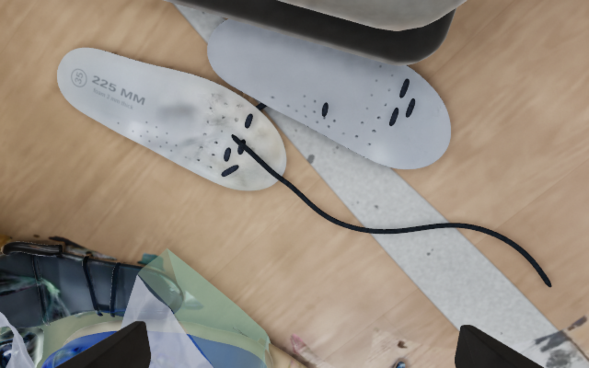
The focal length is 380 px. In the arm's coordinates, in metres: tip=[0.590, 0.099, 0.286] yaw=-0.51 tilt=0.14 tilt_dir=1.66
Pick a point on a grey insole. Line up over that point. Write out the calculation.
Grey insole: pixel (140, 99)
Going straight down, the gripper lands at: (322, 167)
Gap right in the image ≈ -0.162 m
Gap up in the image ≈ 0.061 m
Image right, in the arm's axes = (cos(yaw), sin(yaw)) = (cos(-0.51), sin(-0.51)) = (0.873, -0.488)
Image up, in the arm's axes = (-sin(yaw), cos(yaw)) = (0.488, 0.873)
Move = gap right × image right + gap up × image up = -0.162 × (0.873, -0.488) + 0.061 × (0.488, 0.873) = (-0.112, 0.132) m
Goal = tip + move = (0.590, 0.099) + (-0.112, 0.132) = (0.478, 0.231) m
Length of the move = √((-0.112)² + 0.132²) = 0.173 m
Lined up to begin with (within 0.02 m)? 0.173 ≥ 0.02, so no
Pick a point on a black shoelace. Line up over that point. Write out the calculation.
Black shoelace: pixel (295, 189)
Going straight down, the gripper lands at: (322, 167)
Gap right in the image ≈ -0.023 m
Gap up in the image ≈ -0.020 m
Image right, in the arm's axes = (cos(yaw), sin(yaw)) = (cos(-0.51), sin(-0.51)) = (0.873, -0.488)
Image up, in the arm's axes = (-sin(yaw), cos(yaw)) = (0.488, 0.873)
Move = gap right × image right + gap up × image up = -0.023 × (0.873, -0.488) + (-0.020) × (0.488, 0.873) = (-0.030, -0.006) m
Goal = tip + move = (0.590, 0.099) + (-0.030, -0.006) = (0.560, 0.093) m
Length of the move = √((-0.030)² + (-0.006)²) = 0.031 m
Lined up to begin with (within 0.02 m)? 0.031 ≥ 0.02, so no
